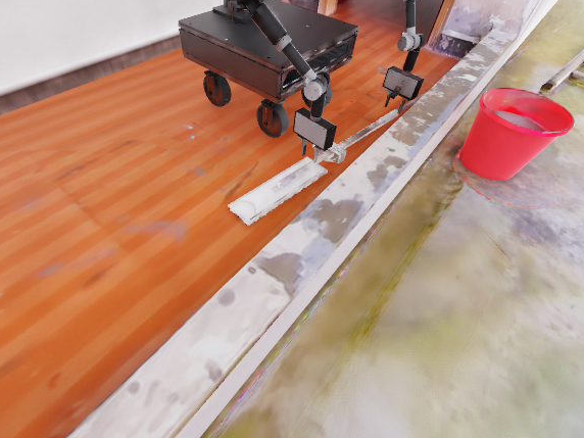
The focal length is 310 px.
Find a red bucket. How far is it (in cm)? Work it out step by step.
Pixel: (491, 138)
Edge pixels: (502, 180), (534, 93)
Size in the image = sqrt((534 - 502)^2 + (180 - 93)^2) = 93 px
Actual size: about 35.3 cm
Distance from the camera = focal length * actual size / size in the image = 310 * 35.3 / 93 = 117.7 cm
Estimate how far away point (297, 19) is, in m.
1.299
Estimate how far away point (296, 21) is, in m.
1.284
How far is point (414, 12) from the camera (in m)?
1.186
